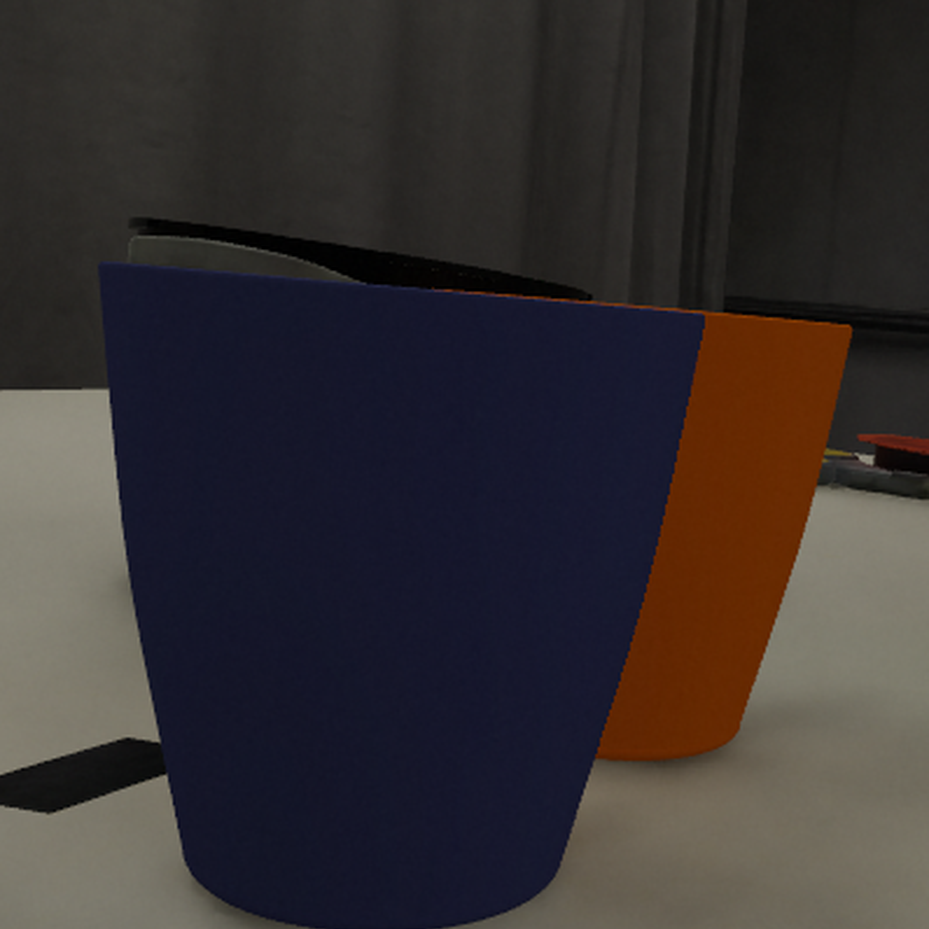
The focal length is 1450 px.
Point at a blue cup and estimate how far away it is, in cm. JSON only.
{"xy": [446, 517], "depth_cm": 16.1}
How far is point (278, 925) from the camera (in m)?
0.181
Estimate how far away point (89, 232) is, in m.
1.401
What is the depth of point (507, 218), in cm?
192.9
